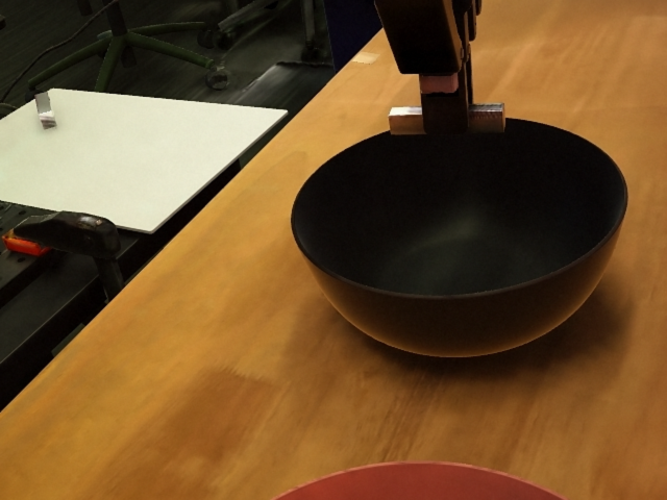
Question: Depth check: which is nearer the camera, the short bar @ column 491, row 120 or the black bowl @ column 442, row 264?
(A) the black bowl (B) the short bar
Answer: (B) the short bar

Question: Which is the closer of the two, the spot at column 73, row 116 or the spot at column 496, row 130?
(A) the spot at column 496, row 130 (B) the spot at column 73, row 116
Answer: (A) the spot at column 496, row 130

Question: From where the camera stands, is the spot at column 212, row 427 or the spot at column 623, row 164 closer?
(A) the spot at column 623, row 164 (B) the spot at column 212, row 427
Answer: (B) the spot at column 212, row 427

